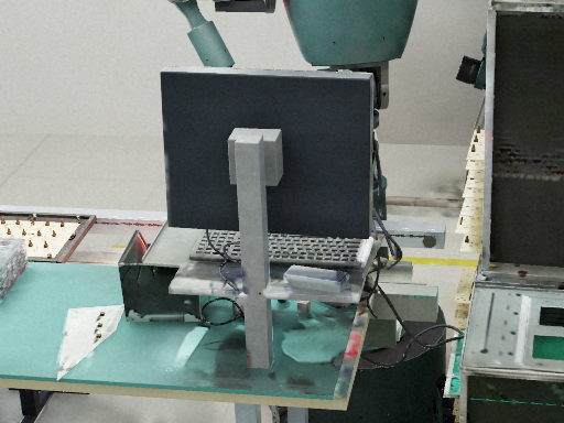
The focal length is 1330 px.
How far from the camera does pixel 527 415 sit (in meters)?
2.386

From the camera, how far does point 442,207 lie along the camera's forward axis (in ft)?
15.131

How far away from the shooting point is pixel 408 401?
3280mm

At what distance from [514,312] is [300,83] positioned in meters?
0.679

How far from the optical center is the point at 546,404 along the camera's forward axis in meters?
2.368

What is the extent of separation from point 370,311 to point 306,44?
771mm

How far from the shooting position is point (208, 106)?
221.6cm

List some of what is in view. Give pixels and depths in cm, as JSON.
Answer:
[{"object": "dark grey carrier", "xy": [85, 228], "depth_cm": 285.2}, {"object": "flat white sheet", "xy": [98, 327], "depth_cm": 243.9}, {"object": "monitor", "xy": [229, 100], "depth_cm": 220.5}]

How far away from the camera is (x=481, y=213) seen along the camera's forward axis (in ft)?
8.696

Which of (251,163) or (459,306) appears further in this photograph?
(459,306)

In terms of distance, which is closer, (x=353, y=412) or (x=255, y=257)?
(x=255, y=257)

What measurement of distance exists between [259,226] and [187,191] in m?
0.172

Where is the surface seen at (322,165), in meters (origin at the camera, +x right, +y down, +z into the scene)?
(0.067, -0.076, 2.211)

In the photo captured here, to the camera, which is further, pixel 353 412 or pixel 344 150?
pixel 353 412

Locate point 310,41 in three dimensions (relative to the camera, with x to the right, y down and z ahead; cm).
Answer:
(6.3, -38.1, 297.3)

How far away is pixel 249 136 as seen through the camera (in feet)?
7.037

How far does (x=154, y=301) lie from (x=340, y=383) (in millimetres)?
406

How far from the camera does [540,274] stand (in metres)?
2.625
